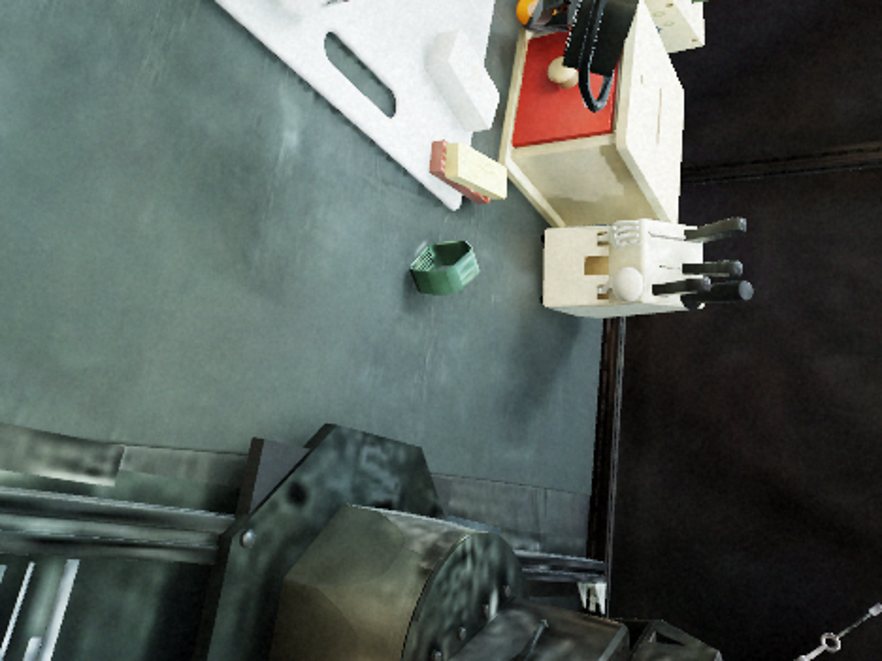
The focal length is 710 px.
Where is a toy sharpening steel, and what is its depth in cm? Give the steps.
Position in the image: (730, 290)
Endpoints: (680, 301), (751, 288)
Span in the image = √((751 - 680)² + (301 - 288)²) = 72 px
True span ≈ 5.8 cm
Depth = focal length · true span / span in the image = 710 · 5.8 / 72 = 57.2 cm
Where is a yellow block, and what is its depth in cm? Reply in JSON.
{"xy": [483, 172], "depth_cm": 52.8}
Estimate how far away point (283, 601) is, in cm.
33.8
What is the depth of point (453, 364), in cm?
53.2
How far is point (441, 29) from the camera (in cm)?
53.6
